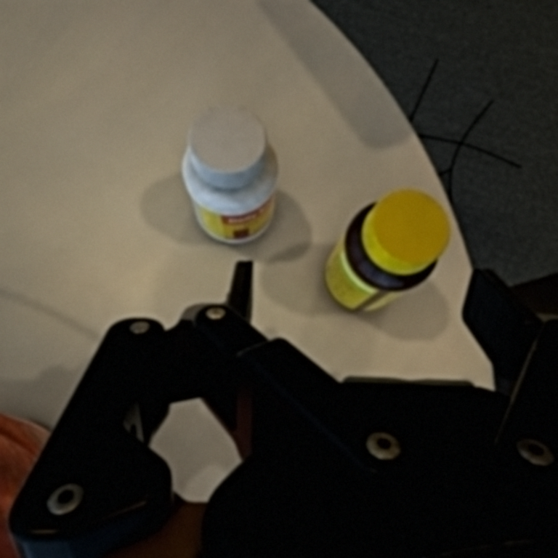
Checking: how far is the spot at (127,78) from my camera right now?
(A) 0.335 metres
(B) 0.203 metres
(A) 0.335 metres
I'd like the distance from the camera to the spot at (155,461).
(A) 0.075 metres
(B) 0.303 metres
(C) 0.119 metres
(D) 0.190 metres
(A) 0.075 metres
Which one is closer up, the spot at (27,269) or the spot at (32,479)?
(A) the spot at (27,269)
(B) the spot at (32,479)
(B) the spot at (32,479)
How far does the spot at (130,182) lie from the point of view of this shot?
(A) 0.495 metres
(B) 0.317 metres
(B) 0.317 metres
